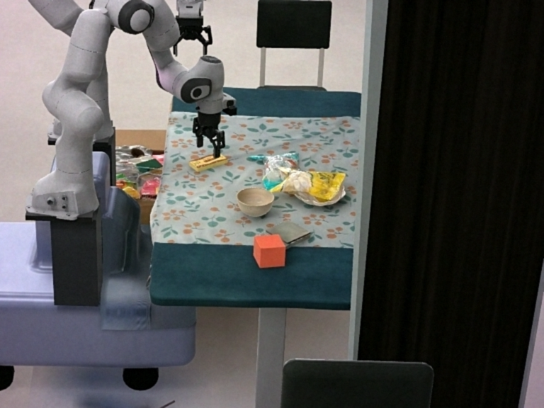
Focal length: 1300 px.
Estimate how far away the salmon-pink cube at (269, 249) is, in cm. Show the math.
Real size ≈ 9.5 cm
Edge pixels: (269, 235), (269, 267)
Apparent size = 267 − 235 = 32 px
Distance = focal length × real size / apparent size = 1300 × 9.5 / 32 = 385.9 cm
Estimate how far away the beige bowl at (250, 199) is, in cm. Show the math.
Real size ≈ 11.0 cm
Edge pixels: (237, 202), (273, 202)
Apparent size = 273 − 237 = 36 px
Distance = focal length × real size / apparent size = 1300 × 11.0 / 36 = 397.2 cm
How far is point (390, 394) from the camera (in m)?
2.895
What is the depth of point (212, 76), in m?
4.101
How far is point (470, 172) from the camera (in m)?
3.442
